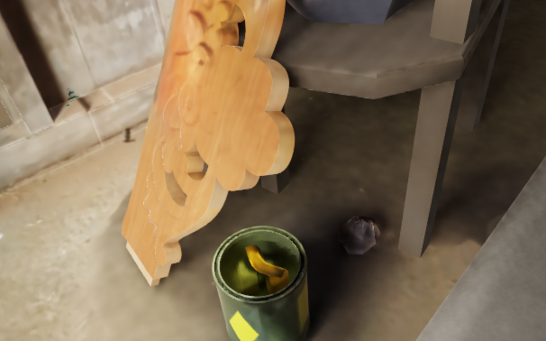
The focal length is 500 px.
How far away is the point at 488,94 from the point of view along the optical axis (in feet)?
3.28

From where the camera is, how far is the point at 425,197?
64.2cm

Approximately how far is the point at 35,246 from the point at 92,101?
29.2cm

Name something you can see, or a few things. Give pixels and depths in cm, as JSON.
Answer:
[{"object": "orange carved panel", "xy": [241, 137], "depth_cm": 50.8}, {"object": "green can", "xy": [258, 265], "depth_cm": 58.8}]

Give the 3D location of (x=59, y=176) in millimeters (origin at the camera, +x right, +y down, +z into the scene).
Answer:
(-390, 11, 918)

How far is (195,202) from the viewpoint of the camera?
585 mm

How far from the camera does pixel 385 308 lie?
2.189 feet

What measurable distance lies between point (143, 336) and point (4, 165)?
42.8 cm

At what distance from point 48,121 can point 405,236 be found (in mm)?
636

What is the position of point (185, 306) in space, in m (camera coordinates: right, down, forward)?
(-0.121, 0.187, 0.693)

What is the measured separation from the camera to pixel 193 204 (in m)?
0.59

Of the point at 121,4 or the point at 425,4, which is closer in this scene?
the point at 425,4

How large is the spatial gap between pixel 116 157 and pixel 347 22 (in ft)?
1.86

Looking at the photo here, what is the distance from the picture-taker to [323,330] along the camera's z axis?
65.0 cm

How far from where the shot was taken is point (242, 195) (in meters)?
0.85

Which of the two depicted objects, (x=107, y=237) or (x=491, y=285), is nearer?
(x=491, y=285)

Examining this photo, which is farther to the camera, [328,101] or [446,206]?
[328,101]

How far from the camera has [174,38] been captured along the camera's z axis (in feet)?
1.96
